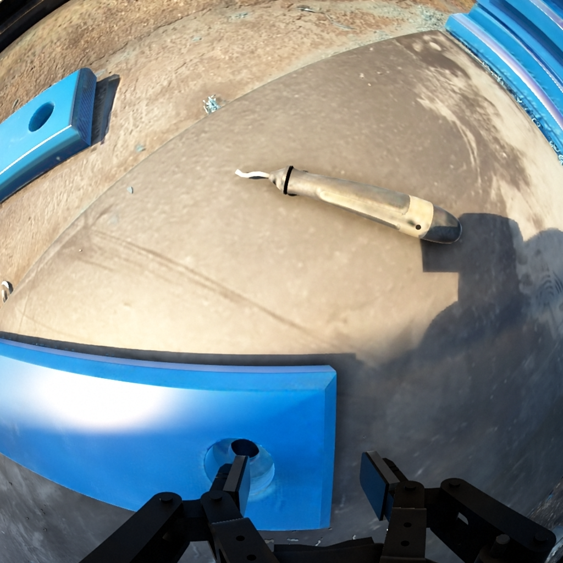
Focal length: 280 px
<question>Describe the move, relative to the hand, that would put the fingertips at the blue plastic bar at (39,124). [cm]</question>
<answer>29.8 cm to the left, 29.2 cm up, 4.0 cm forward.</answer>
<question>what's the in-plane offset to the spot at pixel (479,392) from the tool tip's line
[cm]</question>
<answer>13.4 cm to the right, 2.2 cm up.</answer>
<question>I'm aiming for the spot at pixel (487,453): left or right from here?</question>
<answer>Right.</answer>
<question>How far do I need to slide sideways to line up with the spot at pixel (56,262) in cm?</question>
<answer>19.3 cm to the left.</answer>
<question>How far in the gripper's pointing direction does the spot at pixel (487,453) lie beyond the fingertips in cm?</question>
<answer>3.4 cm.</answer>
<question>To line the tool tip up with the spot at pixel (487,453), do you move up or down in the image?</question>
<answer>Down.</answer>
